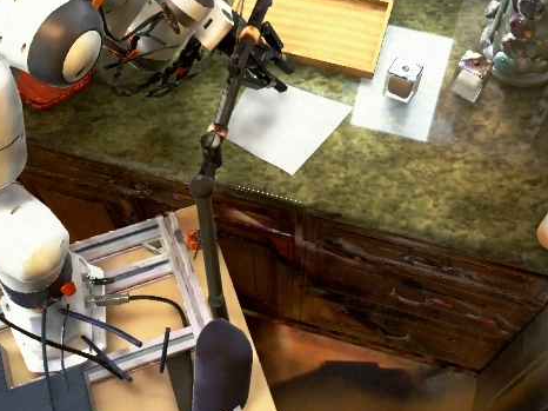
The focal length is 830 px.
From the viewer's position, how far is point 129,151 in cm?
156.0

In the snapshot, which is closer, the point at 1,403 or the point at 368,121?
the point at 1,403

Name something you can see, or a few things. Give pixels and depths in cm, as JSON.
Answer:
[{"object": "small container", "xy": [461, 86], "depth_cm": 157.1}]

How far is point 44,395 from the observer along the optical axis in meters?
1.38

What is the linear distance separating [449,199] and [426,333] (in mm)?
621

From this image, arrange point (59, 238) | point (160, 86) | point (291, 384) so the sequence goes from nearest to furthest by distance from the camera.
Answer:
point (59, 238)
point (160, 86)
point (291, 384)

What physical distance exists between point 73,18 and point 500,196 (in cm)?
87.7

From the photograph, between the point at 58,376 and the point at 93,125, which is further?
the point at 93,125

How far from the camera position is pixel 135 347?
1.48 meters

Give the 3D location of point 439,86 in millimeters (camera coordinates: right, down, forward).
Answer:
(323, -232, 1610)

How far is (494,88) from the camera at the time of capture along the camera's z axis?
5.270ft

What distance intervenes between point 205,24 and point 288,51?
0.25 m

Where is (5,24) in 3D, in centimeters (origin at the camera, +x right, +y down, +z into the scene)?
(-31.0, -20.9, 95.6)

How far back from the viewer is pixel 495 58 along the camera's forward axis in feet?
5.11

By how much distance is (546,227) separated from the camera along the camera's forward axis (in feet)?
4.65

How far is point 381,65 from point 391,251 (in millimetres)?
368

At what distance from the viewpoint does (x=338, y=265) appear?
71.09 inches

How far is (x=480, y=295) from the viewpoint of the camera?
168.8 cm
